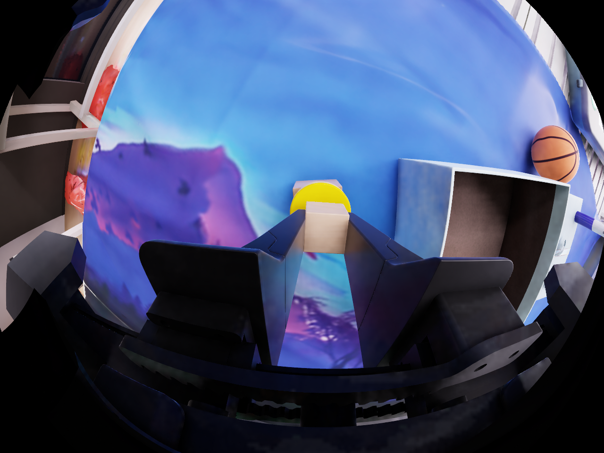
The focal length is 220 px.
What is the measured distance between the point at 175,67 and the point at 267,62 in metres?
0.081

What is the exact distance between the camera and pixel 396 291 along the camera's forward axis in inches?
2.07

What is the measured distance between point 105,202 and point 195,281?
0.235 m

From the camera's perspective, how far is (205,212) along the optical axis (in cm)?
17.0

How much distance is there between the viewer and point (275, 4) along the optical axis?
0.352 ft

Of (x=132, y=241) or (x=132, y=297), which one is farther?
(x=132, y=297)

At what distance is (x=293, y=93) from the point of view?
13.7 centimetres

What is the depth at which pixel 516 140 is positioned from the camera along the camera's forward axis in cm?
13.1

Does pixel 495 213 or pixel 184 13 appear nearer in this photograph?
pixel 184 13

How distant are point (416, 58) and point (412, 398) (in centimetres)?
20.2

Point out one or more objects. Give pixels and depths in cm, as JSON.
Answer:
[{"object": "wooden cube", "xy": [326, 240], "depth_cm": 10.0}, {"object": "small orange basketball", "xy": [541, 165], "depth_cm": 11.3}]

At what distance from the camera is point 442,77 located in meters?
0.123

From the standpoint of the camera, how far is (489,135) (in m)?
0.134

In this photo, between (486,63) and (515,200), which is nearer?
(486,63)

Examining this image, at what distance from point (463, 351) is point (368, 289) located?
4.4 centimetres

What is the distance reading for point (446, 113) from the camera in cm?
13.4

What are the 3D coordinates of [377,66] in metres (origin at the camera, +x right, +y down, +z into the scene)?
(0.055, -0.117, 0.124)

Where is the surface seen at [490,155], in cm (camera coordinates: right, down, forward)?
(17.3, -6.5, 14.0)
